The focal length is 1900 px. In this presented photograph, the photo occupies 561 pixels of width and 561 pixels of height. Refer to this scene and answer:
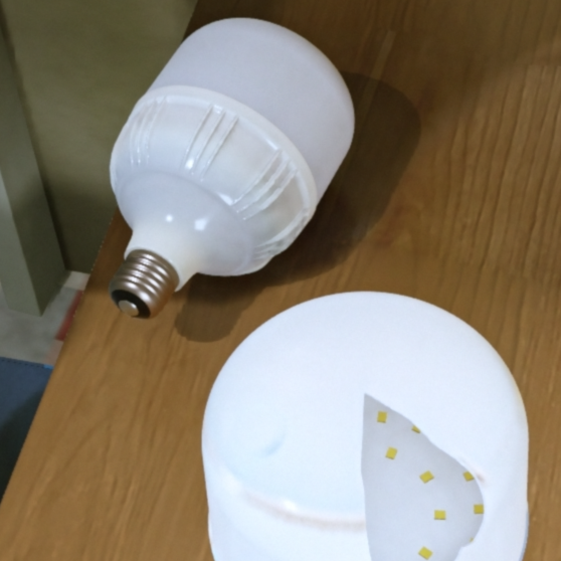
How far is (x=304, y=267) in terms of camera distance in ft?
2.953

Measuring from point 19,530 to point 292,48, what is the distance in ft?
0.813

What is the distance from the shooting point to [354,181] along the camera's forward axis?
0.929 meters

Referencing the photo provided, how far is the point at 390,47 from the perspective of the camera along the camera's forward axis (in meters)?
0.980

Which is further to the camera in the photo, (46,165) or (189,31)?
(46,165)

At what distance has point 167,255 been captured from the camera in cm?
83.0

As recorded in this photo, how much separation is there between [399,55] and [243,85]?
156mm

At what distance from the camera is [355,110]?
95.6cm

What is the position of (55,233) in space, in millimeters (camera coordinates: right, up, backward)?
(-217, 45, -1828)

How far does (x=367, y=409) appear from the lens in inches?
23.64

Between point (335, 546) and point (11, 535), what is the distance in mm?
345

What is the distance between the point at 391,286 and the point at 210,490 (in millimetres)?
367

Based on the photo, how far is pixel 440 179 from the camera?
92.6 centimetres

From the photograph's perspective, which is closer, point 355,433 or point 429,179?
point 355,433

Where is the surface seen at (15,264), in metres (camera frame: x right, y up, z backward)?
(-0.249, 0.015, -1.780)

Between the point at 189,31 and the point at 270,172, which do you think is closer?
the point at 270,172

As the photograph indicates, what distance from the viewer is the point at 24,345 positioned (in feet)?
5.992

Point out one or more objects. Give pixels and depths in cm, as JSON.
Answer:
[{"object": "large white led bulb", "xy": [240, 101], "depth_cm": 83.9}]
